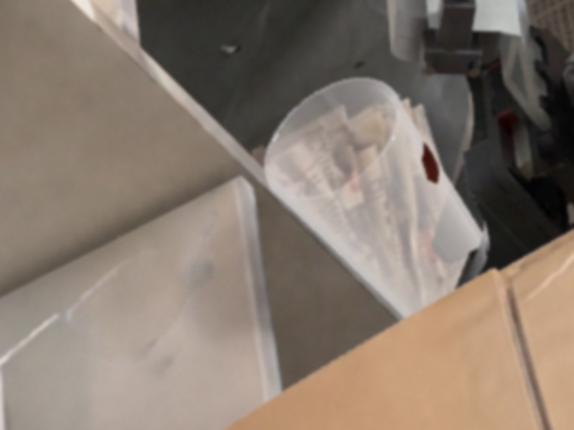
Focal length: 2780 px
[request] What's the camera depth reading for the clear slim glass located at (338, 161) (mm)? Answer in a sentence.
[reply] The distance from the camera to the clear slim glass located at (338, 161) is 1140 millimetres.
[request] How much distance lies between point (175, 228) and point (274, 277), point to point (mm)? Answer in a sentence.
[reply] Taking depth into account, point (175, 228) and point (274, 277) are 72 millimetres apart.
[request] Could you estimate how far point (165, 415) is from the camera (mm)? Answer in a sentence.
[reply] The distance from the camera to point (165, 415) is 1128 millimetres.
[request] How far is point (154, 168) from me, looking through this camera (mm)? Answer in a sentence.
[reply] From the lens, point (154, 168) is about 1183 millimetres away.
